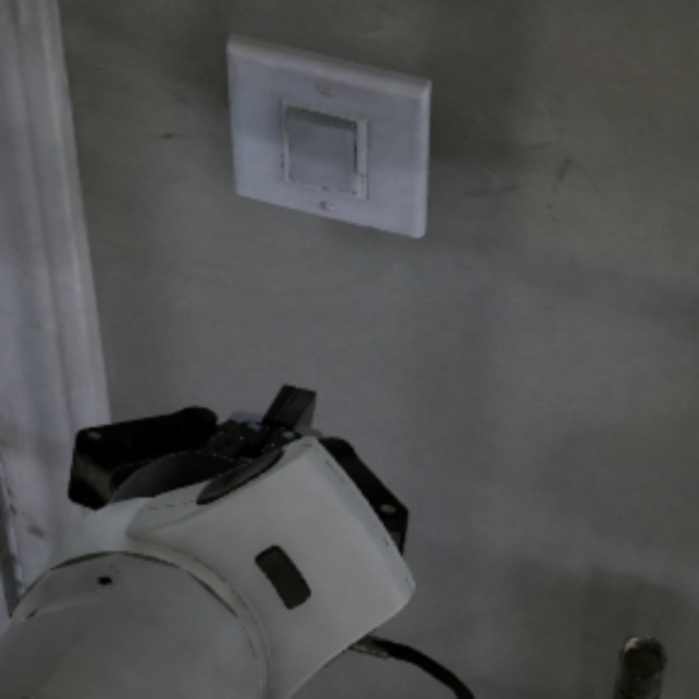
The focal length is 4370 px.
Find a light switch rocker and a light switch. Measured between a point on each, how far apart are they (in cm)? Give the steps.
Light switch rocker: pixel (331, 139), depth ≈ 167.1 cm
Light switch: pixel (256, 93), depth ≈ 166.2 cm
Gap in the image plane ≈ 3.3 cm
Depth gap = 167.1 - 166.2 = 0.9 cm
Total distance = √(gap in the image plane² + depth gap²) = √(3.3² + 0.9²) = 3.4 cm
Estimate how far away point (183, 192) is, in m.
1.774
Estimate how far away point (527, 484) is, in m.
1.943
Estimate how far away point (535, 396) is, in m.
1.858
